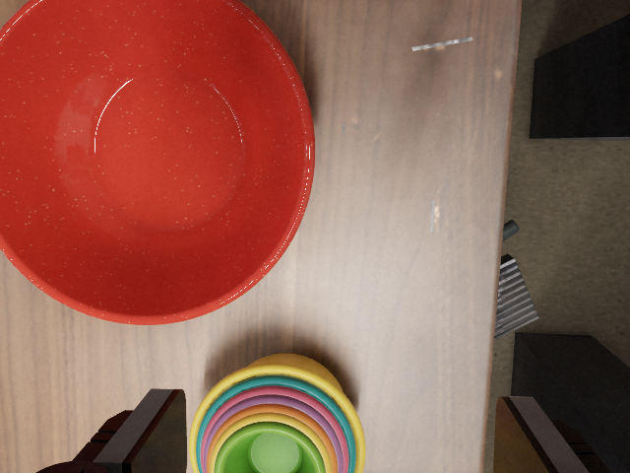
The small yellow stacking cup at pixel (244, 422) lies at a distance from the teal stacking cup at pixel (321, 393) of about 1.5 in.
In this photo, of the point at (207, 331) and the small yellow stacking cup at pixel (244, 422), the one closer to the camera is the small yellow stacking cup at pixel (244, 422).
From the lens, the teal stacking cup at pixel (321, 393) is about 12.5 in away.
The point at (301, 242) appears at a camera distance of 14.3 in.
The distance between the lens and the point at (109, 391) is 15.0 in.
